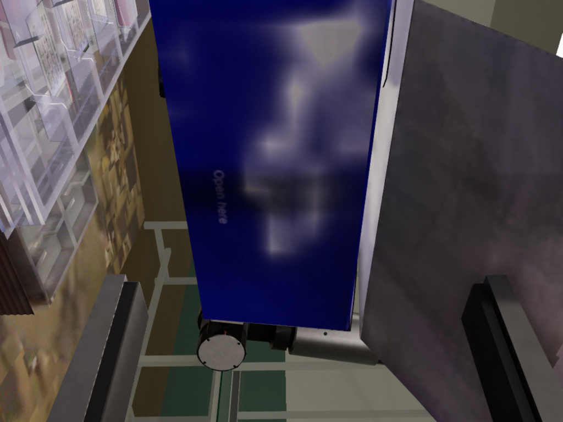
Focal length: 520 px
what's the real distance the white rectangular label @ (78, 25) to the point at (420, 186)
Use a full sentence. A straight line from the white rectangular label @ (78, 25) to the point at (420, 186) would be 46.3 centimeters long.
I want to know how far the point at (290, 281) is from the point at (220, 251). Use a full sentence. A straight line from the point at (290, 281) to the point at (220, 251) would be 2.6 centimeters long.
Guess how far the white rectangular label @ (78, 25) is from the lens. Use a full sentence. The z-distance from the camera to the white rectangular label @ (78, 25) is 49.8 centimeters.
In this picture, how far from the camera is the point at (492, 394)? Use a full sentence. From where the picture was taken, the point at (492, 394) is about 9.8 centimeters away.
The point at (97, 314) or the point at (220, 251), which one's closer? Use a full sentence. Checking the point at (220, 251) against the point at (97, 314), the one with less depth is the point at (97, 314).
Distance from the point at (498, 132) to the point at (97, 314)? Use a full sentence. The Euclidean distance from the point at (97, 314) to the point at (498, 132) measures 8.8 centimeters.
